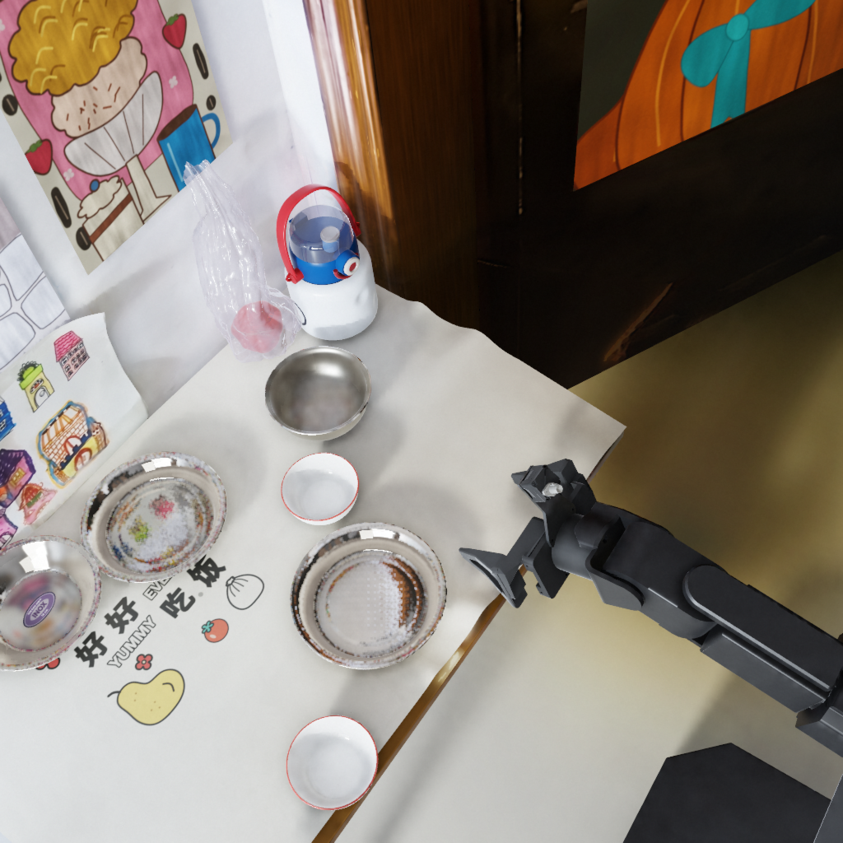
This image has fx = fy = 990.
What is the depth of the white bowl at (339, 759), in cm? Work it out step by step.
Real span ≈ 8.3 cm
Edge pixels: (331, 715), (331, 809)
Span in the image = 809 - 715 = 94 px
Distance = focal length × real span / span in the image = 990 × 8.3 / 94 = 87.4 cm
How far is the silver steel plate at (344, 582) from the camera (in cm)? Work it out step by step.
Real span ≈ 16.1 cm
Edge pixels: (289, 595), (447, 595)
Span in the image = 447 - 289 = 158 px
Distance = focal length × real span / span in the image = 990 × 16.1 / 158 = 100.9 cm
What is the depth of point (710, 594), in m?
0.87
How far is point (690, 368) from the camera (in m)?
1.91
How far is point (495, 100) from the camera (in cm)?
123.9
